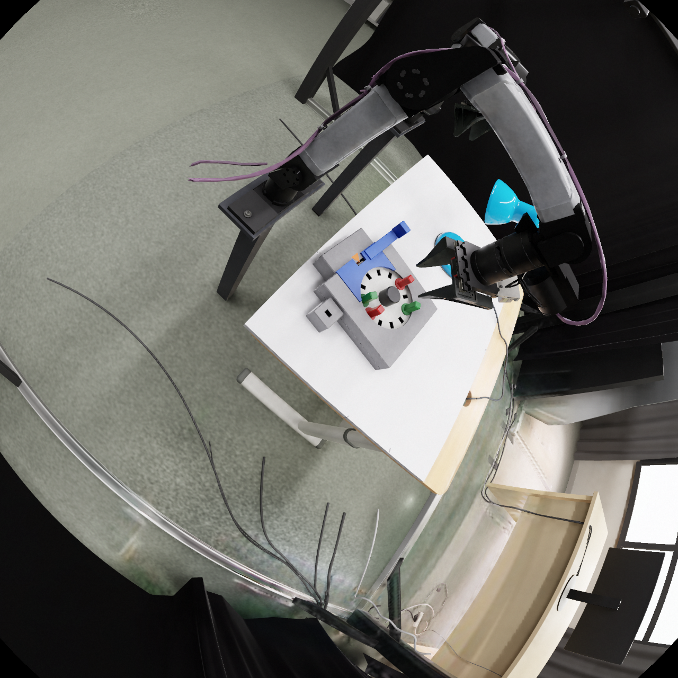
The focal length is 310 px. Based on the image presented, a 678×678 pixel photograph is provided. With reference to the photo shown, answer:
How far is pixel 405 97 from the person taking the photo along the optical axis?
26.2cm

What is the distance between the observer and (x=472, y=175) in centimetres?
147.7

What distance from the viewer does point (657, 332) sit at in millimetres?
999

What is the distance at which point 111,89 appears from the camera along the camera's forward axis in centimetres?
95.7

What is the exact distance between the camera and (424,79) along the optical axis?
0.233 meters

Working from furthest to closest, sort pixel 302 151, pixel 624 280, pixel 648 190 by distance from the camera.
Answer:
1. pixel 624 280
2. pixel 648 190
3. pixel 302 151

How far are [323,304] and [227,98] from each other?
5.208 ft

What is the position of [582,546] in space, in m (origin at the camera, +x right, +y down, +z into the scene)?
(1.162, 0.990, 0.925)

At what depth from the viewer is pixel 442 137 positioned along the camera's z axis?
1.447 metres

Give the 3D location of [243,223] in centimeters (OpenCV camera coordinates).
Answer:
(-17.3, -21.0, 52.1)

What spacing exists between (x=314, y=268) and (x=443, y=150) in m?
1.485

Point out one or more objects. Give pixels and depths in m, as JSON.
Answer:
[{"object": "grey dial board", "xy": [382, 339], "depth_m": 0.570}]

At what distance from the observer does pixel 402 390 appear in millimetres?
631

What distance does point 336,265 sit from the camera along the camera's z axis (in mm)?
556

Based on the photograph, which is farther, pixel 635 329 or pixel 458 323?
pixel 635 329

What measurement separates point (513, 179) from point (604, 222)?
0.537 m

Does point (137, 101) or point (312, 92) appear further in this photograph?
point (312, 92)

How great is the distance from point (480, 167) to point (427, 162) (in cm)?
85.3
